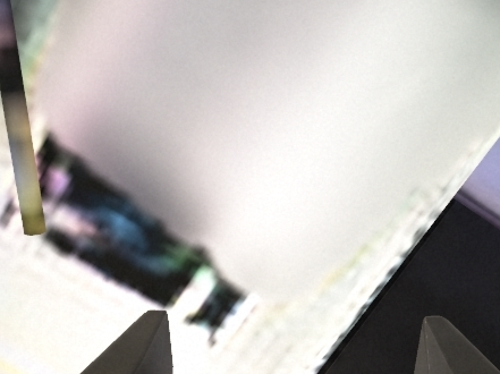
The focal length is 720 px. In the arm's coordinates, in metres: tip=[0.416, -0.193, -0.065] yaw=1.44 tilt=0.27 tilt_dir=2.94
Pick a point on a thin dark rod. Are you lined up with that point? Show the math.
Thin dark rod: at (33, 211)
Where the gripper would land: (292, 275)
Error right in the picture ≈ -0.045 m
Error up in the picture ≈ 0.012 m
Picture right, in the arm's axes = (cos(yaw), sin(yaw)) = (cos(1.44), sin(1.44)) = (0.130, 0.991)
Picture up, in the arm's axes = (-sin(yaw), cos(yaw)) = (-0.991, 0.130)
Move = error right * picture right + error up * picture up = -0.045 * (0.130, 0.991) + 0.012 * (-0.991, 0.130) = (-0.018, -0.043) m
New position = tip + move = (0.416, -0.193) + (-0.018, -0.043) = (0.398, -0.236) m
Length of the move = sqrt((-0.018)^2 + (-0.043)^2) = 0.047 m
Lined up (within 0.02 m)? 0.047 >= 0.02, so no
